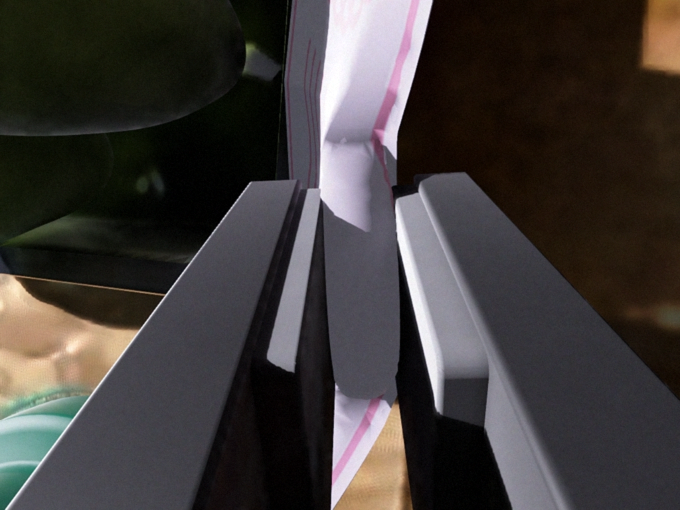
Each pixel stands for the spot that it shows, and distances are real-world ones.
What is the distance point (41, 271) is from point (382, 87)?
0.15 m

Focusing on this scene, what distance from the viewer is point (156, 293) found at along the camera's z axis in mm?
149

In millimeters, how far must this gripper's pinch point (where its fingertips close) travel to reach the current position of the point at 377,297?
14

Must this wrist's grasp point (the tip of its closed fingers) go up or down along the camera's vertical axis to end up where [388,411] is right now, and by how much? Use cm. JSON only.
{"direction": "down", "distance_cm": 2.1}

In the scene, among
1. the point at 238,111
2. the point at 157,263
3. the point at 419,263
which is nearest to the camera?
the point at 419,263

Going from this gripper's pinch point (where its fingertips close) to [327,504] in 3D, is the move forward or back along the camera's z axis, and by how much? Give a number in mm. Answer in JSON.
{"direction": "back", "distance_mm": 21}

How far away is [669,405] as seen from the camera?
0.02 m

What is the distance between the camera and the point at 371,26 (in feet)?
0.20

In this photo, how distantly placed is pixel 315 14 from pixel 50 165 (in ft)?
0.36

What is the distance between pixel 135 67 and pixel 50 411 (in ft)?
0.56

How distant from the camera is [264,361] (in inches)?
1.18

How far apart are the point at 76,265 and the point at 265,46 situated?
104mm

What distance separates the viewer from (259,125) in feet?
0.62

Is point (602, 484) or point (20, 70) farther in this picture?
point (20, 70)

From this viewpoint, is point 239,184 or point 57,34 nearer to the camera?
point 57,34

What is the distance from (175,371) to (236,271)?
0.041 ft

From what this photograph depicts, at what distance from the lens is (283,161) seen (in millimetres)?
130

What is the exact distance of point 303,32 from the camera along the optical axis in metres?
0.10

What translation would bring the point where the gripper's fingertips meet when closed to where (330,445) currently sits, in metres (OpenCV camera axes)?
(-0.004, 0.017, -0.015)

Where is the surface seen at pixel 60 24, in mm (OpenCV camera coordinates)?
(-51, -42, 90)

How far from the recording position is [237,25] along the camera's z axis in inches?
5.62

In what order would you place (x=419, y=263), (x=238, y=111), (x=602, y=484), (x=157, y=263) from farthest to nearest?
(x=238, y=111) > (x=157, y=263) > (x=419, y=263) > (x=602, y=484)

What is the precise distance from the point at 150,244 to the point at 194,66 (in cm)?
6.6

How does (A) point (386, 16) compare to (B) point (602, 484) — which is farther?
(A) point (386, 16)

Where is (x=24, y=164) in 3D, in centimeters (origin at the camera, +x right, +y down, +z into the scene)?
(-9.6, -2.8, 14.9)

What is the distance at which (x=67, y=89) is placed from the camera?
10.1cm

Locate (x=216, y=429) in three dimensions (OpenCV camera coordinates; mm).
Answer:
(-6, 8, 24)
